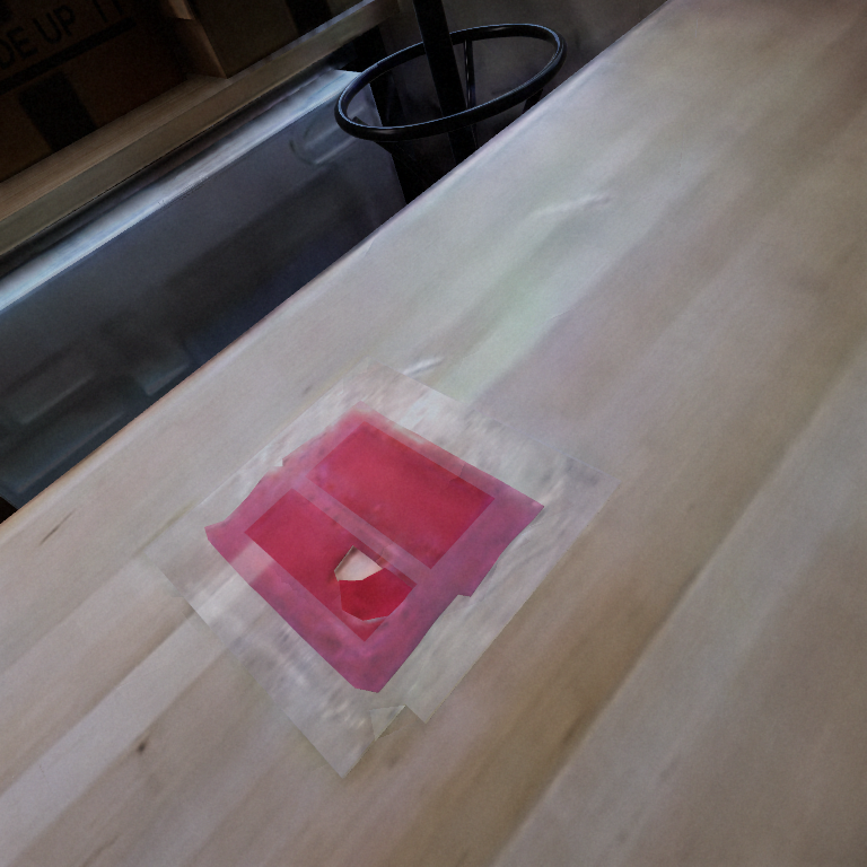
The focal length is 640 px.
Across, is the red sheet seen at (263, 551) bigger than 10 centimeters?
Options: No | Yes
Yes
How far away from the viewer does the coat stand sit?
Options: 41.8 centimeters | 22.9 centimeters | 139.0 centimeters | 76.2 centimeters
76.2 centimeters
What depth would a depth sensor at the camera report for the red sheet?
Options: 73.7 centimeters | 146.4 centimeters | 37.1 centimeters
37.1 centimeters
